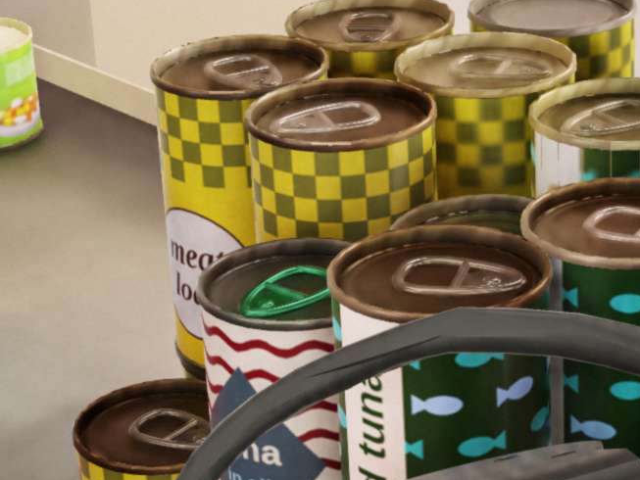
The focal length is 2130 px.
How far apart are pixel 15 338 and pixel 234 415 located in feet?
1.640

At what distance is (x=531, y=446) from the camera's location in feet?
1.688

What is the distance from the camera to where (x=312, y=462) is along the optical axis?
55.6cm

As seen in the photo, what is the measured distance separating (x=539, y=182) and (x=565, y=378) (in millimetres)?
91

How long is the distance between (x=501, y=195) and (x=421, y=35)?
84 mm

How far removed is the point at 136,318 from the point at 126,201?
14.1 cm

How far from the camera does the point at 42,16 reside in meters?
1.472

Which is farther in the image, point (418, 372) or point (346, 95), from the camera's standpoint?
point (346, 95)

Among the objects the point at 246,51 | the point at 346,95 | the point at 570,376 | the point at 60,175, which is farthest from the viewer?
the point at 60,175

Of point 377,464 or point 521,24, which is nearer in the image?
point 377,464

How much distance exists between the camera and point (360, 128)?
607 millimetres

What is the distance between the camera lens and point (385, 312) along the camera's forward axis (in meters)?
0.493

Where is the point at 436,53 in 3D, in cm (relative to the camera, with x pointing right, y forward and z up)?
(3.7, 66.8, 5.9)

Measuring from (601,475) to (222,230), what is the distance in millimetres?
270

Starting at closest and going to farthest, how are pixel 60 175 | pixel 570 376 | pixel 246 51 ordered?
1. pixel 570 376
2. pixel 246 51
3. pixel 60 175

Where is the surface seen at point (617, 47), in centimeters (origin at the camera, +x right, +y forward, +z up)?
(9.5, 68.1, 6.2)

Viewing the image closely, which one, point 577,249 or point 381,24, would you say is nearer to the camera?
point 577,249

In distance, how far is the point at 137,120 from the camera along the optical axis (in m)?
1.187

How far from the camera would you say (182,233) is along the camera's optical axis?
0.662m

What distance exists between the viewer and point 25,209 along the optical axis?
1.074 metres

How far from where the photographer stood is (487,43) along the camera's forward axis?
0.671 meters

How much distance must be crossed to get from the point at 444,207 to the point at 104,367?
0.329 m

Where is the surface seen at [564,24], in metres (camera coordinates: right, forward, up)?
(0.079, 0.689, 0.070)
